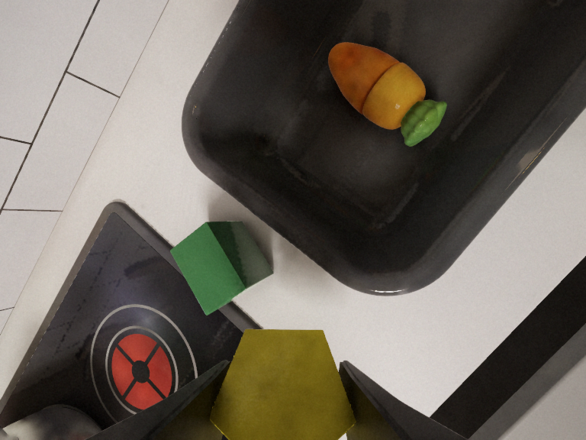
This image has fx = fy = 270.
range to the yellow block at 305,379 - 3.1 in
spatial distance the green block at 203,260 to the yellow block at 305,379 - 2.9 in
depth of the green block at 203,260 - 5.1 in
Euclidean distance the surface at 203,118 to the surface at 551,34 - 8.5 in
